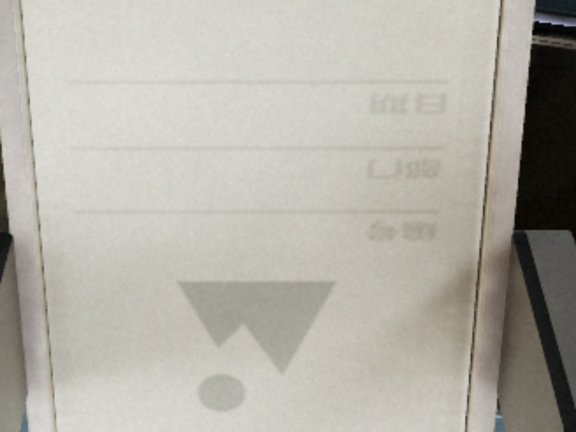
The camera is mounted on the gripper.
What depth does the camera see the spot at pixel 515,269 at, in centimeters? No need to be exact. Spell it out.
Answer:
Seventeen centimetres.
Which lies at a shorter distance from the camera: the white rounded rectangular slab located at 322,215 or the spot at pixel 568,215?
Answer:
The white rounded rectangular slab located at 322,215.
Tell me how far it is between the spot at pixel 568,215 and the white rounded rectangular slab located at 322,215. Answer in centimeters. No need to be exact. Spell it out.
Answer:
Nine centimetres.
